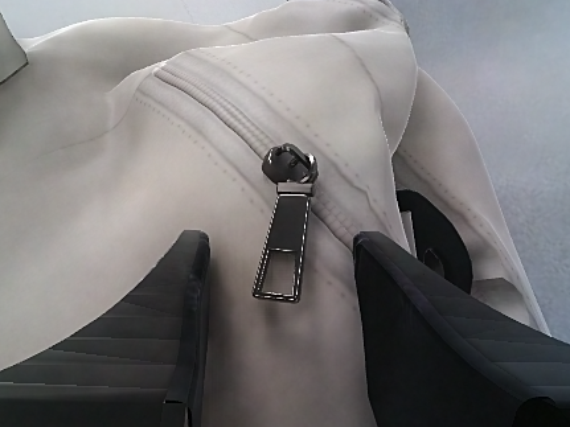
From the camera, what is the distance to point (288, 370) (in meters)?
0.107

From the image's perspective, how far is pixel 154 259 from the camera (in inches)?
4.70

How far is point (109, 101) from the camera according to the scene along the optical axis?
0.170 meters

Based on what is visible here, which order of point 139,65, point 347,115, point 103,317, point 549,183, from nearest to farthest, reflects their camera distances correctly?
1. point 103,317
2. point 347,115
3. point 139,65
4. point 549,183

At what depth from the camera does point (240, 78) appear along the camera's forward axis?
0.140 meters

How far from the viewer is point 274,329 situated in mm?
109

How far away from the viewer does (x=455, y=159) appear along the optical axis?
17.9 centimetres

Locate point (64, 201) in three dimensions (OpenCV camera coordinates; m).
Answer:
(-0.061, -0.003, 0.145)

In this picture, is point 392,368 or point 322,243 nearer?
point 392,368

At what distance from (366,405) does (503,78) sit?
1.063 feet

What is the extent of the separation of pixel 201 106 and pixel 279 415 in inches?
3.03

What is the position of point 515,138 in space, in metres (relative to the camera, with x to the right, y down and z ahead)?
(0.152, -0.050, 0.378)

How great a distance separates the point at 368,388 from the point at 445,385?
37mm

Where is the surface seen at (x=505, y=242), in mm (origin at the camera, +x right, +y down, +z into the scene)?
(65, 9, 170)

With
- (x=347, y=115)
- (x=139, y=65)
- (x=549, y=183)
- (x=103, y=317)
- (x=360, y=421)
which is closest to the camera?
(x=103, y=317)

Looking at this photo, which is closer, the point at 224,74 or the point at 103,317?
the point at 103,317

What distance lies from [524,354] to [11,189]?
0.134m

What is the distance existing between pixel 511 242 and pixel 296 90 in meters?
0.088

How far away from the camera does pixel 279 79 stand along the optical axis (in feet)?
0.450

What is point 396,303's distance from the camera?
9.0cm

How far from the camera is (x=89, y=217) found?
0.139 metres

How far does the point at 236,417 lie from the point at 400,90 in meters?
0.091

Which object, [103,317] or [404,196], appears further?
[404,196]
